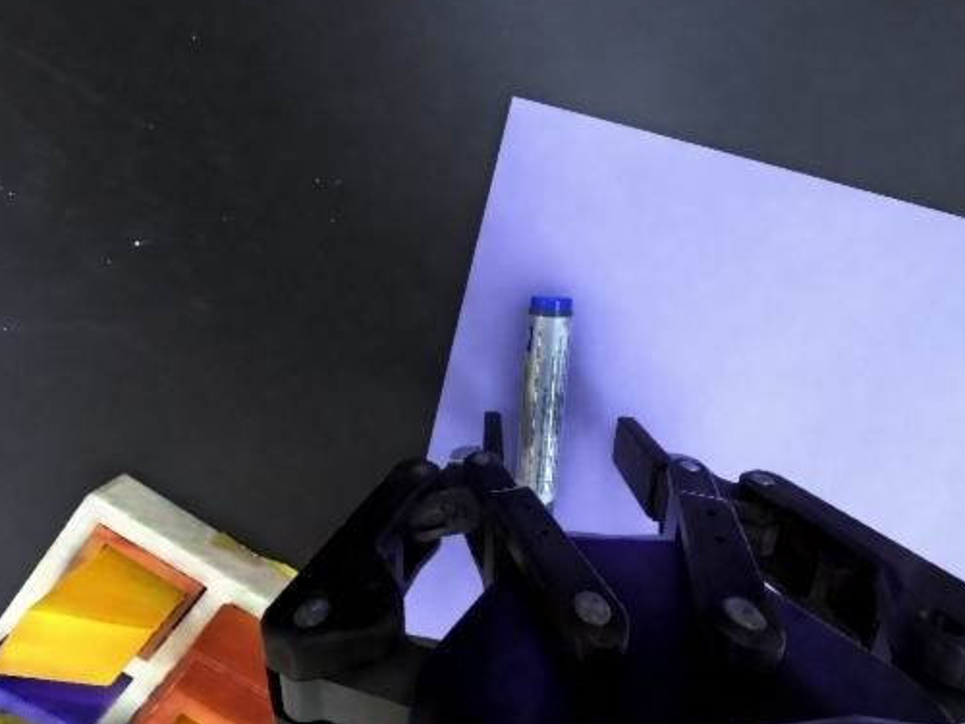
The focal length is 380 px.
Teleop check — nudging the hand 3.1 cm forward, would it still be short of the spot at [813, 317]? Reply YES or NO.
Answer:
NO
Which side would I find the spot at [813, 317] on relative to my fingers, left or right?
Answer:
right
